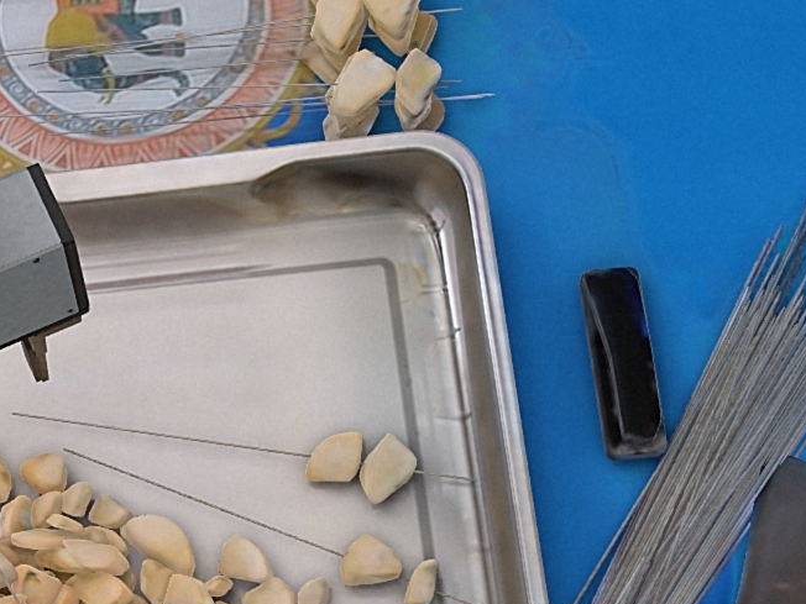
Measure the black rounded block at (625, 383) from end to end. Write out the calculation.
Physical span ≈ 11.9 cm
Edge pixels: (607, 268), (637, 458)
Apparent span = √((637 − 607)² + (458 − 268)²) = 192 px
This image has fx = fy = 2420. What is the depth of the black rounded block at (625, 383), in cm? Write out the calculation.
Distance = focal length × physical span / apparent span = 2420 × 11.9 / 192 = 150.0 cm
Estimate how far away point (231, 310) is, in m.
1.505
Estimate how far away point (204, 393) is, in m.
1.488
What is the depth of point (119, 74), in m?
1.556
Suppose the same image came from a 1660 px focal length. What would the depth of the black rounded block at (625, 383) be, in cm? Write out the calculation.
Distance = focal length × physical span / apparent span = 1660 × 11.9 / 192 = 102.9 cm
